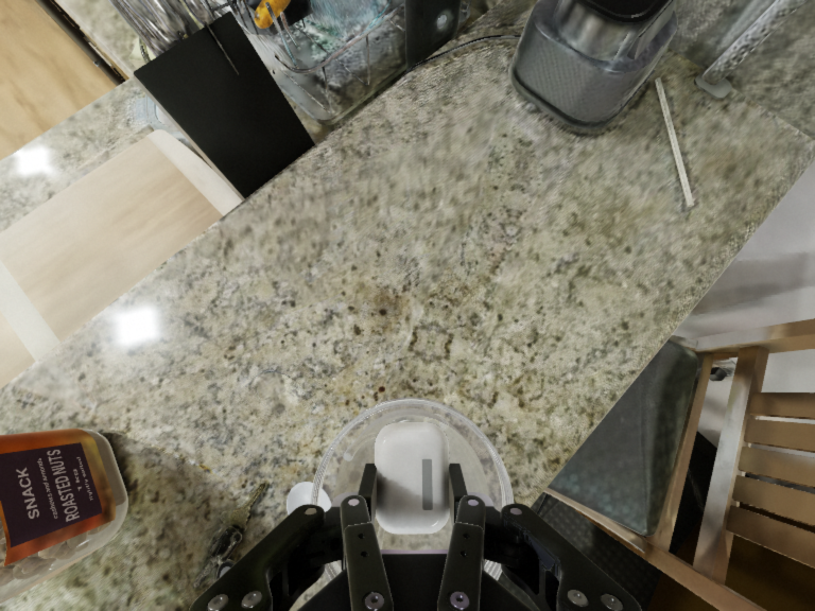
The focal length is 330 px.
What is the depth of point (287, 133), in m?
0.461
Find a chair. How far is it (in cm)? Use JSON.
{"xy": [635, 451], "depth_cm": 66.5}
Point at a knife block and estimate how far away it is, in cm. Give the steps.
Position in the image: (255, 128)
Edges: (176, 128), (268, 70)
Span in the image = √((268 − 176)² + (128 − 70)²) = 109 px
Physical span ≈ 13.4 cm
Depth = focal length × physical span / span in the image = 330 × 13.4 / 109 = 40.6 cm
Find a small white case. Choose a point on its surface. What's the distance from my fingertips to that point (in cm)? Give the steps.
Where the fingertips would meet: pixel (412, 479), depth ≈ 19.9 cm
Small white case: pixel (402, 485), depth ≈ 18.5 cm
Ahead = object depth − fingertip depth = 18.5 − 19.9 = -1.4 cm
Right of the fingertips ≈ -0.5 cm
Down from the fingertips ≈ -0.4 cm
Straight-line distance = √(ahead² + right² + down²) = √((-1.4)² + (-0.5)² + (-0.4)²) = 1.5 cm
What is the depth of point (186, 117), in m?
0.393
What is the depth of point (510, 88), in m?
0.476
